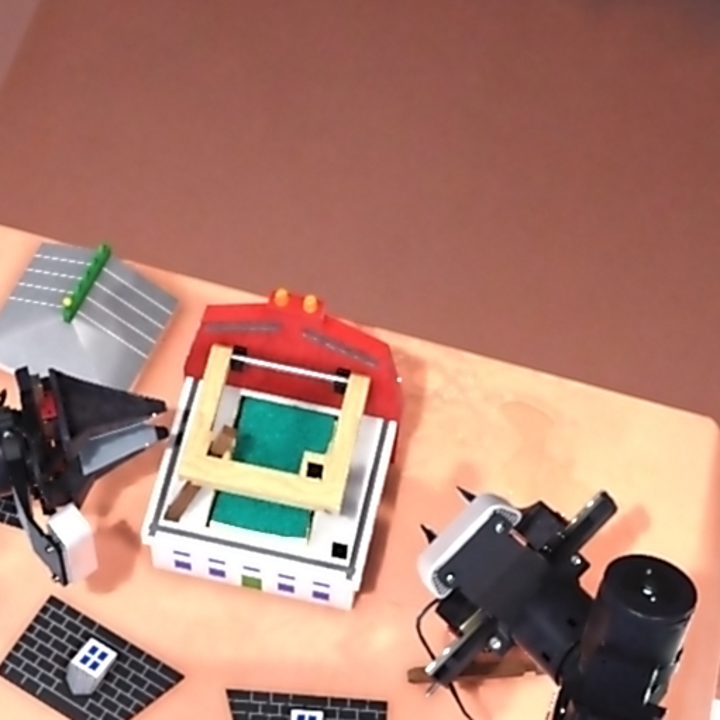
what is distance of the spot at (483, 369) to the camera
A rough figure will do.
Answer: 1.7 meters
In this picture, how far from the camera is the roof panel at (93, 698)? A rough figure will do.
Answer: 1.6 meters
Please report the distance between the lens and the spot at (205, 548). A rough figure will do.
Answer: 1.5 meters
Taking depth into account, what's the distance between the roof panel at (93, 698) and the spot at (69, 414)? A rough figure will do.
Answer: 0.2 meters
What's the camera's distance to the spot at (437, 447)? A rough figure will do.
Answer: 1.7 meters
